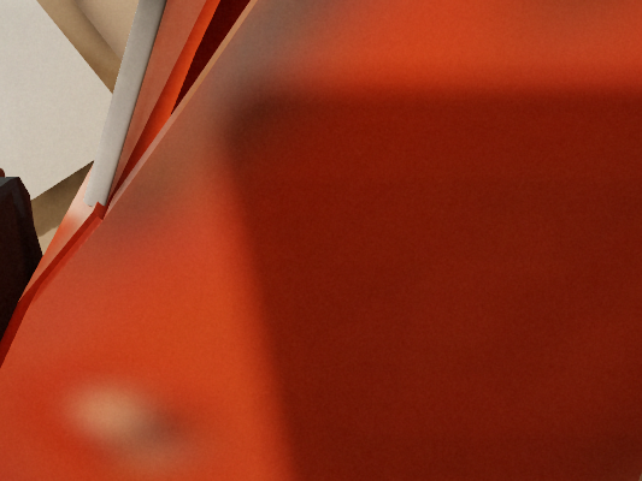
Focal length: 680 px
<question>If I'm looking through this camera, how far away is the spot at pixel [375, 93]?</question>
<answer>3.1 centimetres</answer>
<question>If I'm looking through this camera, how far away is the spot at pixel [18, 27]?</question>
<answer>15.9 centimetres</answer>
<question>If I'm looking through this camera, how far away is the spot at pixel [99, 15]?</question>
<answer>17.4 centimetres</answer>
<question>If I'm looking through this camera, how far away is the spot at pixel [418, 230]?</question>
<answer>3.5 centimetres</answer>
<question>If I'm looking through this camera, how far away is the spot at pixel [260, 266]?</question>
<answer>3.6 centimetres</answer>
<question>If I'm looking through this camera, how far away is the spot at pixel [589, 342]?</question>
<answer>3.9 centimetres</answer>
